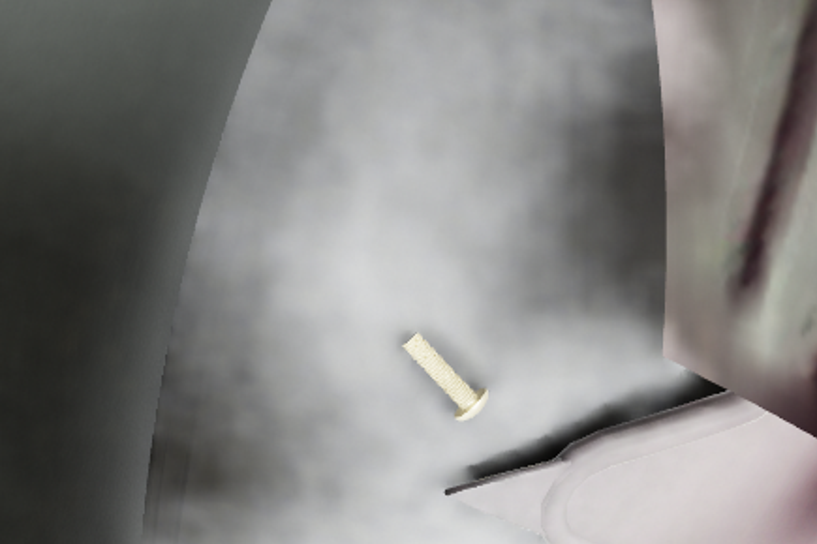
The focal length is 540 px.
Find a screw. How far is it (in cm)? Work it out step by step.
Pixel: (457, 385)
Edge pixels: (407, 340), (478, 411)
Size in pixels = √((478 − 407)² + (411 − 340)²) = 100 px
Real size ≈ 2.7 cm
Depth = focal length × real size ÷ size in pixels = 540 × 2.7 ÷ 100 = 14.6 cm
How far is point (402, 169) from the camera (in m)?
0.140
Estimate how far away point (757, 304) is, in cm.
11.5
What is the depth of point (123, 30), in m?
0.065
